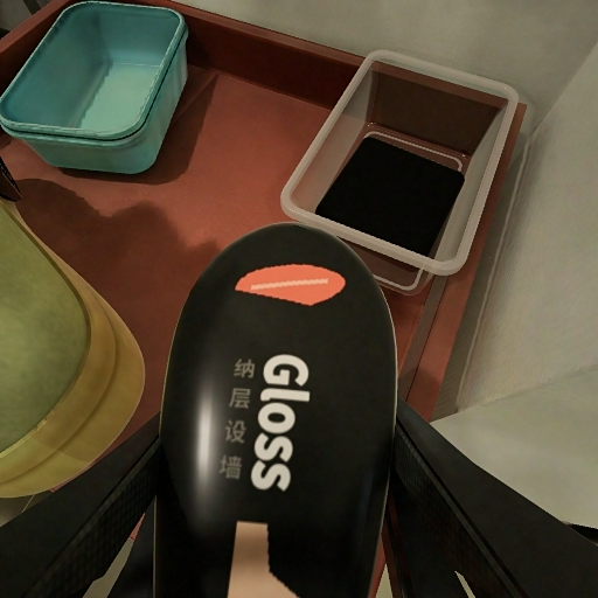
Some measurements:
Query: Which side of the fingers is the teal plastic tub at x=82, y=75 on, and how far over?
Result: left 206 mm
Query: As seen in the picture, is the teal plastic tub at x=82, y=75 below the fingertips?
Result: no
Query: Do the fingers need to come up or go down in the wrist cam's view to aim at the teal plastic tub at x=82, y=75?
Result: up
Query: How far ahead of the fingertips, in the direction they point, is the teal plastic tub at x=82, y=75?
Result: 367 mm
